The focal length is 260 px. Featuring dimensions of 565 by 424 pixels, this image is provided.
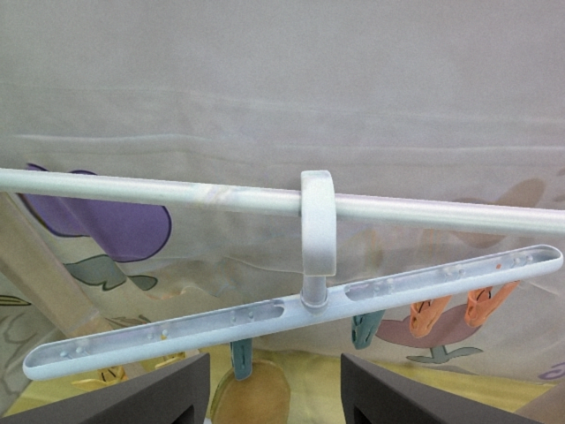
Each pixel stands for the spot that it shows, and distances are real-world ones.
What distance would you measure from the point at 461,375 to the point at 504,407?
0.215 feet

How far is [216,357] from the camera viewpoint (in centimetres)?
48.7

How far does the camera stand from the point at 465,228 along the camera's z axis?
0.112 m

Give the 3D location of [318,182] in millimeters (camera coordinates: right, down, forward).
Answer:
(16, -14, 116)

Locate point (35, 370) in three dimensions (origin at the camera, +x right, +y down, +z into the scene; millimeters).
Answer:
(-149, 96, 155)

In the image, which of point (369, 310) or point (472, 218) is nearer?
point (472, 218)

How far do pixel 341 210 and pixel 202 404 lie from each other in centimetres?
8.6

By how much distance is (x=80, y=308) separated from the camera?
0.757 feet

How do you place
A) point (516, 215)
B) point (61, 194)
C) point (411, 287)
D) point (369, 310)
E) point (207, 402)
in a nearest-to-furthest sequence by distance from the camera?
1. point (207, 402)
2. point (516, 215)
3. point (61, 194)
4. point (369, 310)
5. point (411, 287)

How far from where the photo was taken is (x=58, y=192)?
0.442 feet

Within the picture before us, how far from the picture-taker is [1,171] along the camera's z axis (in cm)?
13.9

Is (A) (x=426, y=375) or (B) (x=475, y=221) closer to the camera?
(B) (x=475, y=221)

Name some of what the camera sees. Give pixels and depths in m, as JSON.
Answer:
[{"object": "clothes hanger", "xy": [177, 334], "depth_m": 0.181}, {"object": "wooden drying rack", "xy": [54, 280], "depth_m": 0.205}]

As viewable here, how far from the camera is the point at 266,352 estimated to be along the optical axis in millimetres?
493

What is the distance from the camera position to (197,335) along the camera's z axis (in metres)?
0.162

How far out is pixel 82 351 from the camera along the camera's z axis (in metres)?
0.163

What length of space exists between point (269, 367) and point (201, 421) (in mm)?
173

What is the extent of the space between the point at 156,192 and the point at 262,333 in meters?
0.111
